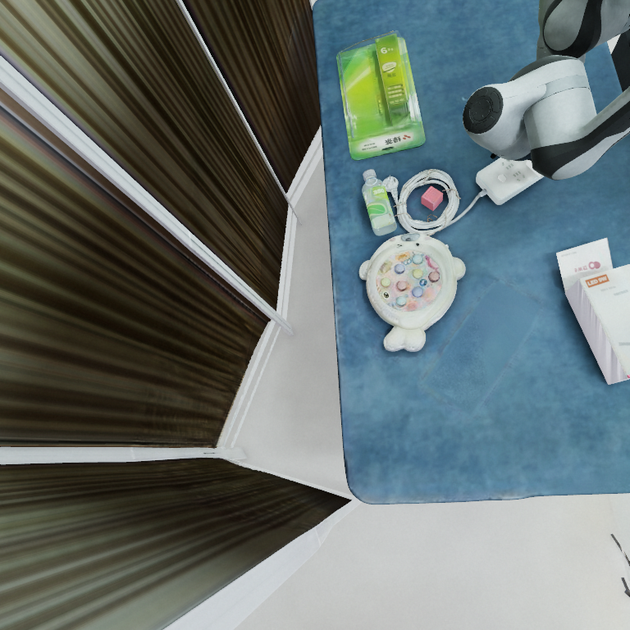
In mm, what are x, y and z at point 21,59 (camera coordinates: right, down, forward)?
(-409, -357, 633)

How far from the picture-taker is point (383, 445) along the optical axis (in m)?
0.968

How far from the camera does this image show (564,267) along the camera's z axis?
0.958m

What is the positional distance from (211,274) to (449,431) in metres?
0.708

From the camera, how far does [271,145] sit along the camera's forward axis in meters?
1.629

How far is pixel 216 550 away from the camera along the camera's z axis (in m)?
0.591

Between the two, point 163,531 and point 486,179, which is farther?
point 486,179

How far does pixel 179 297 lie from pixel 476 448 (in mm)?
759

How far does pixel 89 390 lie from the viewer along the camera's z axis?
91.6cm

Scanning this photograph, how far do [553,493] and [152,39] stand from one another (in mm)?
1203

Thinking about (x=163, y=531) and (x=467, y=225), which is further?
(x=467, y=225)

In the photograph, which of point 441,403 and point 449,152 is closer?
point 441,403

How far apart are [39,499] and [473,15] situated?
146.0 centimetres

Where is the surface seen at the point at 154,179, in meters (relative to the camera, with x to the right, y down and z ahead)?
(-0.334, -0.283, 0.944)

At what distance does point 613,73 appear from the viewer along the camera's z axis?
1.086 meters

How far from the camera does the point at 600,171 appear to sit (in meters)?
1.026

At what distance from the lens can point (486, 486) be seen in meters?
0.902
